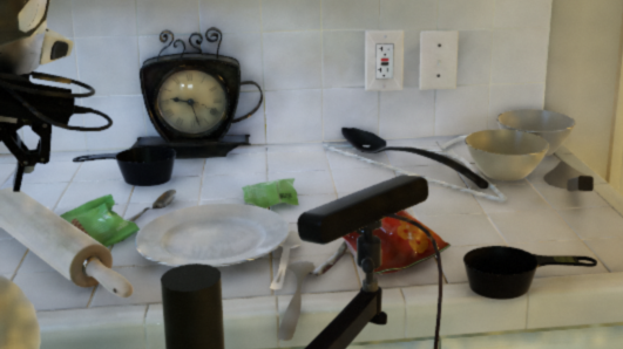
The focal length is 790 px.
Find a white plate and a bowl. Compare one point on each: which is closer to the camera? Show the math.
White plate: pixel (229, 230), depth ≈ 115.5 cm
Bowl: pixel (501, 161), depth ≈ 133.3 cm
Depths: 115.5 < 133.3
Answer: white plate
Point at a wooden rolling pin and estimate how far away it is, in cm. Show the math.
Position in the image: (81, 257)
Edges: (50, 265), (76, 227)
Size in the image = √((76 - 50)² + (265 - 227)²) = 46 px
Physical size ≈ 5.7 cm
Depth = focal length × physical size / size in the image = 790 × 5.7 / 46 = 97.9 cm
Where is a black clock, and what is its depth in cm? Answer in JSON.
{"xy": [173, 98], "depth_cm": 143.4}
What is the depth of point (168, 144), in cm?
146.0
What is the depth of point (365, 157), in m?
1.488
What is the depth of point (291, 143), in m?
1.552
